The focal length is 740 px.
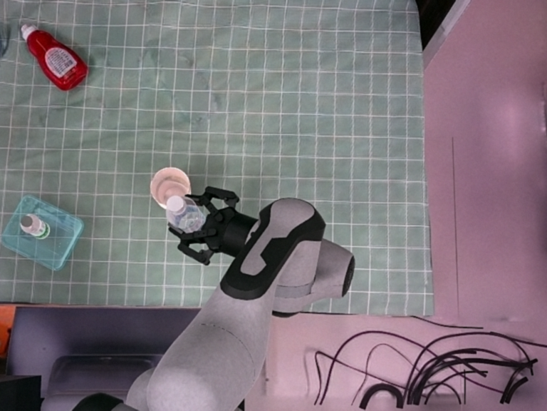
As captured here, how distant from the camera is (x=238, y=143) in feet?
5.299

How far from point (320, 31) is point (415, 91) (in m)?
0.253

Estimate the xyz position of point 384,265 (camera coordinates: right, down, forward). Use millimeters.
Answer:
(235, 128, 1582)

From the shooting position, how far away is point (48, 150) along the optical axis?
159.2cm

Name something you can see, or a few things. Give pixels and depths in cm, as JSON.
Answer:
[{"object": "small white bottle", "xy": [31, 227], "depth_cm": 140.3}, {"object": "red ketchup bottle", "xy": [39, 43], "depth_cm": 158.6}, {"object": "teal food container lid", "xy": [47, 252], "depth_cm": 150.3}]

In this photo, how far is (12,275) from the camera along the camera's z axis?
154.0cm

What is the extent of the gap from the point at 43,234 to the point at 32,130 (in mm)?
261

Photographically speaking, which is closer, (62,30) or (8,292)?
(8,292)

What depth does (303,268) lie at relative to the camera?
109.1 centimetres

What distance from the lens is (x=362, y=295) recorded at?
1.568m

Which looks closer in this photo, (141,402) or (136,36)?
(141,402)

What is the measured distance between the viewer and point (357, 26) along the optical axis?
167.8cm

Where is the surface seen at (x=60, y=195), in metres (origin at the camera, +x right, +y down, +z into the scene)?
(-0.456, -0.021, 1.575)

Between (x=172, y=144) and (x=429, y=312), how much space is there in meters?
0.655

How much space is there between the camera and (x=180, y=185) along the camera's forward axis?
1561 mm

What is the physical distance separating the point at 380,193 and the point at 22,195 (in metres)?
0.771

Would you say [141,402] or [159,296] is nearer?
[141,402]

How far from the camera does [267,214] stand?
1081 millimetres
